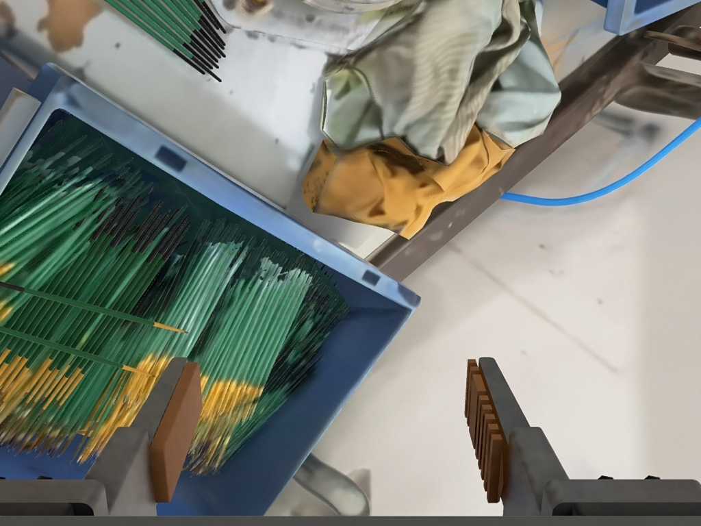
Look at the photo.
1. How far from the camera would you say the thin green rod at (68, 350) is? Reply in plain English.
The thin green rod at (68, 350) has a depth from the camera of 52.8 cm.
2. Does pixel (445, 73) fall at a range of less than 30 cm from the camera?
No.
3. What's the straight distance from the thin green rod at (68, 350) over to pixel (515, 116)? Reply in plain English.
The thin green rod at (68, 350) and pixel (515, 116) sit about 46.2 cm from each other.
